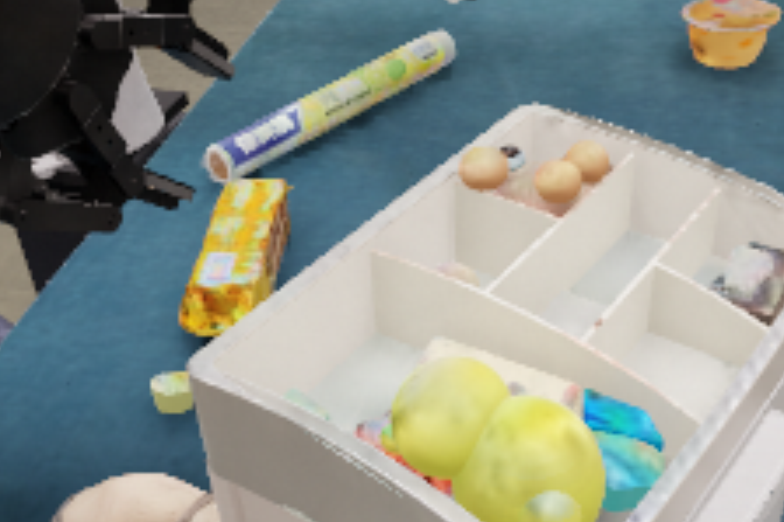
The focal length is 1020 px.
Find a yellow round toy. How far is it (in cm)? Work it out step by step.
Location: (470, 432)
Edge pixels: (409, 373), (594, 521)
Apparent size = sqrt((594 - 409)**2 + (521 - 373)**2) = 237 px
True size ~ 6.5 cm
Depth = focal length * true size / apparent size = 1020 * 6.5 / 237 = 28.0 cm
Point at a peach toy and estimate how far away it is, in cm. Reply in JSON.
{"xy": [568, 190], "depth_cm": 38.5}
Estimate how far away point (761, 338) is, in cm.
34.9
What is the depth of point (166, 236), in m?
0.84
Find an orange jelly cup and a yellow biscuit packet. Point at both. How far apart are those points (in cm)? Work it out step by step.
Orange jelly cup: at (722, 33), depth ~ 96.7 cm
Yellow biscuit packet: at (253, 257), depth ~ 72.8 cm
Gap across the image ~ 47.5 cm
Depth gap = 96.7 - 72.8 = 23.9 cm
Total distance = sqrt(gap across the image**2 + depth gap**2) = sqrt(47.5**2 + 23.9**2) = 53.2 cm
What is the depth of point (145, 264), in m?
0.81
